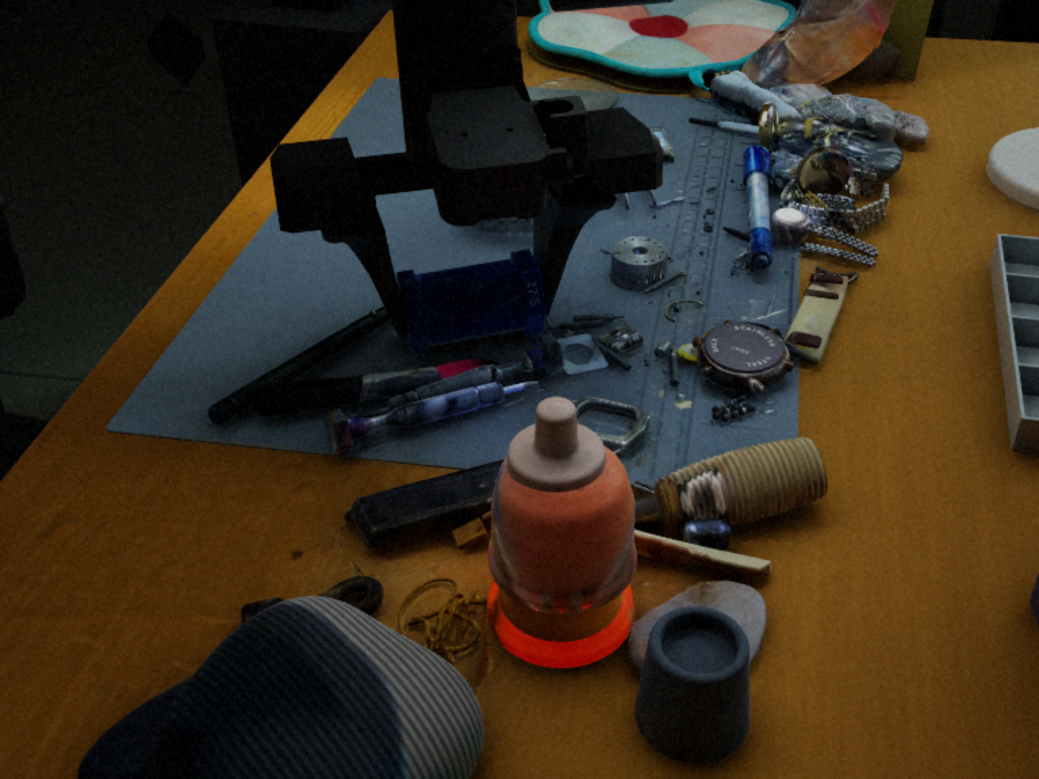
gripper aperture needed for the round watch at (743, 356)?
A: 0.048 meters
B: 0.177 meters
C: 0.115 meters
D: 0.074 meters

A: 0.048 meters

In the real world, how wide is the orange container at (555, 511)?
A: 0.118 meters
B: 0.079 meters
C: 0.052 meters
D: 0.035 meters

C: 0.052 meters

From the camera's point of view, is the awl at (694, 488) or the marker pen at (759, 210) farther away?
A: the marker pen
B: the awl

A: the marker pen

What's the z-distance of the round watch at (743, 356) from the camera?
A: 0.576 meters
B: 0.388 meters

A: 0.576 meters

